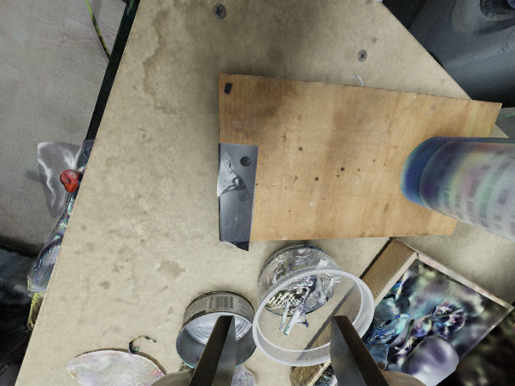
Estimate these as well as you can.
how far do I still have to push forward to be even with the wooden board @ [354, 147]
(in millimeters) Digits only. 112
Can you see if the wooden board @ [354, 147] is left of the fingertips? No
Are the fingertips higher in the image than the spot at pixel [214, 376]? Yes
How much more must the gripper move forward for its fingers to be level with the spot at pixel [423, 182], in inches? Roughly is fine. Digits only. 4
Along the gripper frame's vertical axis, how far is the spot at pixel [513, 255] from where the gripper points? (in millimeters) down: 28
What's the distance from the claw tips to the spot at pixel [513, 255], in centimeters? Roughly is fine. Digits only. 40
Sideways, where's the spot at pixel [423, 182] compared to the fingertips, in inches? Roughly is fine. right: 5
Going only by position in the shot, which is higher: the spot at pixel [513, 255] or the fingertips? The spot at pixel [513, 255]
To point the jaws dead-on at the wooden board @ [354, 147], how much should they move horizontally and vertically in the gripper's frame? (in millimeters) right: 68; up: 101
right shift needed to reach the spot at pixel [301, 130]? Yes
